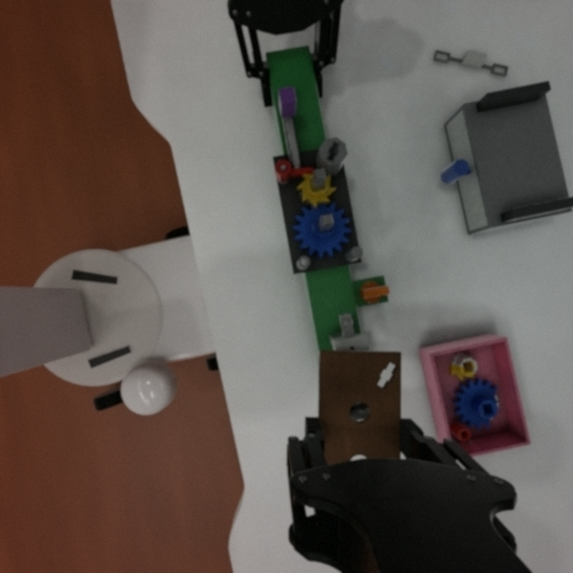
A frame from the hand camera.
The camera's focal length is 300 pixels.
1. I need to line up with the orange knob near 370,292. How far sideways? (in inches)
It's 0.9 in right.
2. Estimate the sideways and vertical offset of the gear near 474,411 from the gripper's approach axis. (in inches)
Shift 5.3 in right and 0.9 in down.
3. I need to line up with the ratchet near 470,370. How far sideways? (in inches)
It's 5.1 in right.
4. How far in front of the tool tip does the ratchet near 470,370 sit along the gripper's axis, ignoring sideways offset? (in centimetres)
Approximately 9.2 cm.
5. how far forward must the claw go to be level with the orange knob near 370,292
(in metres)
0.054 m along the approach axis.
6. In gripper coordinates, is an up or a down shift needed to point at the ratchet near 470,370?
Shift up.
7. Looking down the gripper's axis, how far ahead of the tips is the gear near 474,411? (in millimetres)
Looks like 93 mm.
